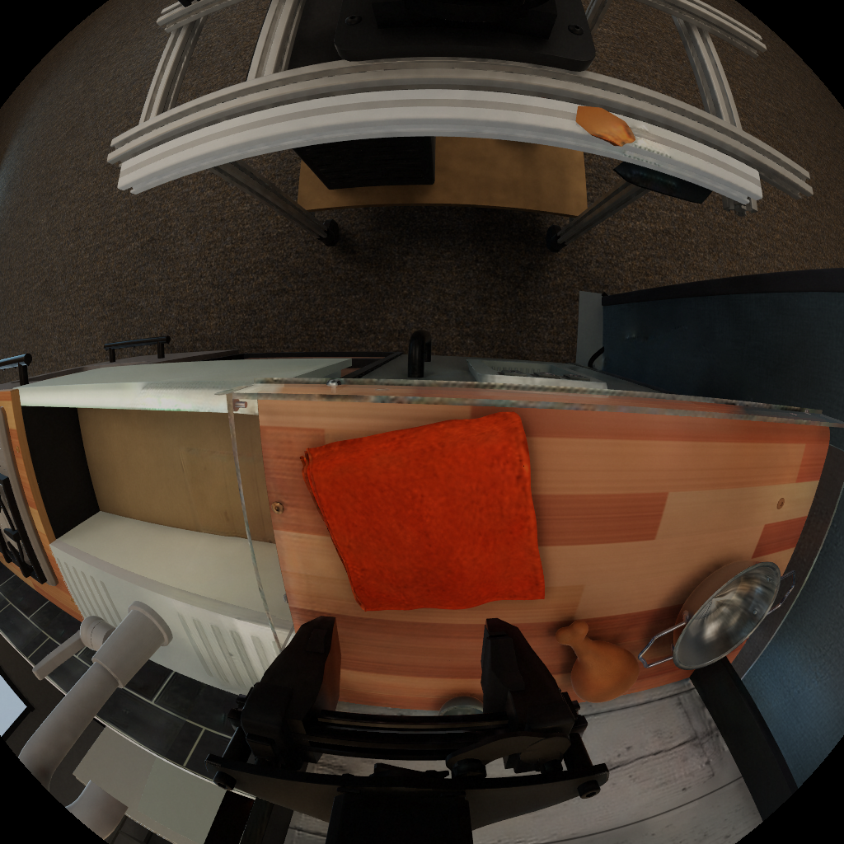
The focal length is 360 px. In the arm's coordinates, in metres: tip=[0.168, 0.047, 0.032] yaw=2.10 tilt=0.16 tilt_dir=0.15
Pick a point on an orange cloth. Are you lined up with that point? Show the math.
Orange cloth: pixel (414, 514)
Spot straight below the gripper: (422, 552)
Error right in the picture ~ -0.004 m
Error up in the picture ~ 0.022 m
Picture right, in the arm's axes = (cos(yaw), sin(yaw)) = (cos(2.10), sin(2.10)) = (-0.505, 0.863)
Picture up, in the arm's axes = (-sin(yaw), cos(yaw)) = (-0.863, -0.505)
Move = error right * picture right + error up * picture up = -0.004 * (-0.505, 0.863) + 0.022 * (-0.863, -0.505) = (-0.017, -0.015) m
Target = tip + move = (0.168, 0.047) + (-0.017, -0.015) = (0.151, 0.032) m
Distance to move = sqrt((-0.017)**2 + (-0.015)**2) = 0.023 m
Lined up (within 0.02 m)? 0.023 >= 0.02, so no
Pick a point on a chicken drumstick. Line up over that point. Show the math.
Chicken drumstick: pixel (590, 680)
Spot straight below the gripper: (422, 552)
Error right in the picture ~ 0.110 m
Error up in the picture ~ -0.099 m
Picture right, in the arm's axes = (cos(yaw), sin(yaw)) = (cos(2.10), sin(2.10)) = (-0.505, 0.863)
Picture up, in the arm's axes = (-sin(yaw), cos(yaw)) = (-0.863, -0.505)
Move = error right * picture right + error up * picture up = 0.110 * (-0.505, 0.863) + (-0.099) * (-0.863, -0.505) = (0.030, 0.145) m
Target = tip + move = (0.168, 0.047) + (0.030, 0.145) = (0.198, 0.192) m
Distance to move = sqrt(0.030**2 + 0.145**2) = 0.148 m
Lined up already (within 0.02 m)? 0.148 >= 0.02, so no
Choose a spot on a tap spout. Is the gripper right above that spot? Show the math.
Tap spout: pixel (108, 681)
Spot straight below the gripper: (422, 552)
Error right in the picture ~ -0.232 m
Error up in the picture ~ -0.120 m
Picture right, in the arm's axes = (cos(yaw), sin(yaw)) = (cos(2.10), sin(2.10)) = (-0.505, 0.863)
Picture up, in the arm's axes = (-sin(yaw), cos(yaw)) = (-0.863, -0.505)
Move = error right * picture right + error up * picture up = -0.232 * (-0.505, 0.863) + (-0.120) * (-0.863, -0.505) = (0.221, -0.140) m
Target = tip + move = (0.168, 0.047) + (0.221, -0.140) = (0.389, -0.093) m
Distance to move = sqrt(0.221**2 + (-0.140)**2) = 0.262 m
Lined up (within 0.02 m)? 0.262 >= 0.02, so no
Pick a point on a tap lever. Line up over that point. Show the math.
Tap lever: pixel (82, 635)
Spot straight below the gripper: (422, 552)
Error right in the picture ~ -0.289 m
Error up in the picture ~ -0.116 m
Picture right, in the arm's axes = (cos(yaw), sin(yaw)) = (cos(2.10), sin(2.10)) = (-0.505, 0.863)
Picture up, in the arm's axes = (-sin(yaw), cos(yaw)) = (-0.863, -0.505)
Move = error right * picture right + error up * picture up = -0.289 * (-0.505, 0.863) + (-0.116) * (-0.863, -0.505) = (0.246, -0.191) m
Target = tip + move = (0.168, 0.047) + (0.246, -0.191) = (0.414, -0.144) m
Distance to move = sqrt(0.246**2 + (-0.191)**2) = 0.311 m
Lined up already (within 0.02 m)? 0.311 >= 0.02, so no
